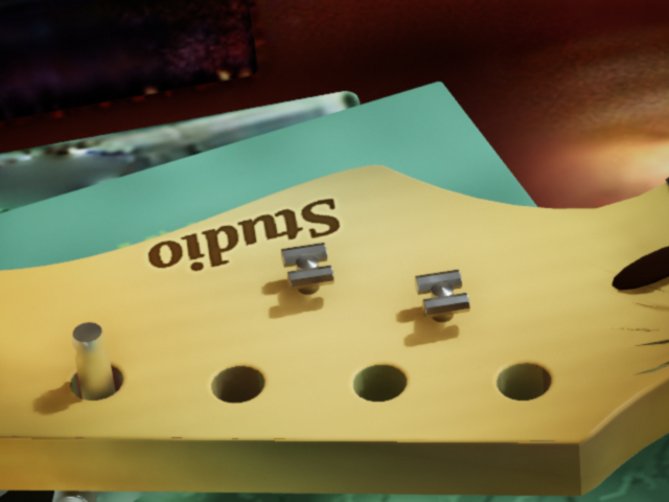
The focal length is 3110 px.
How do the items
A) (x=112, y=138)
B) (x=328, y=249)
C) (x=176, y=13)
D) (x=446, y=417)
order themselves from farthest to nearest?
(x=176, y=13) > (x=112, y=138) > (x=328, y=249) > (x=446, y=417)

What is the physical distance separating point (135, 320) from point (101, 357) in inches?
0.72

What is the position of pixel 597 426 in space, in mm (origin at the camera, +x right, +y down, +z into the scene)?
(44, 30, 526)

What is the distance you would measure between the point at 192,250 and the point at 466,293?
55 mm

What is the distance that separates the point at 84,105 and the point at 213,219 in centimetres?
14.8

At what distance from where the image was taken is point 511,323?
0.547m

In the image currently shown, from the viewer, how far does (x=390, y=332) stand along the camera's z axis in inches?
21.59

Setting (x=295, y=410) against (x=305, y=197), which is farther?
(x=305, y=197)

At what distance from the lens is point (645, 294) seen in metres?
0.549

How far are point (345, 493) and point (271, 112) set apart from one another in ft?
0.462

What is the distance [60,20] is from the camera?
70.2 cm

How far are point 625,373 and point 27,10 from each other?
0.714 ft

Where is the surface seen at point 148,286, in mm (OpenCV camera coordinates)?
(-34, 6, 563)

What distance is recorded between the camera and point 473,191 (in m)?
0.616

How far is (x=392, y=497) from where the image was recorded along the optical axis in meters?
0.554

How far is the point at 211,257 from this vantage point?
1.862ft

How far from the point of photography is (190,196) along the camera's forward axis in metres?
0.622

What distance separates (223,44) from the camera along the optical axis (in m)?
0.713

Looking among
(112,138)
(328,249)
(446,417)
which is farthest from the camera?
(112,138)

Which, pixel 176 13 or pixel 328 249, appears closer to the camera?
pixel 328 249

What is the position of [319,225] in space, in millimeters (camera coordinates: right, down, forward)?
(-3, -5, 572)

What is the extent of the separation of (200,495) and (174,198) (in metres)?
0.084

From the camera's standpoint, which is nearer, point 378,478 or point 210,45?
point 378,478
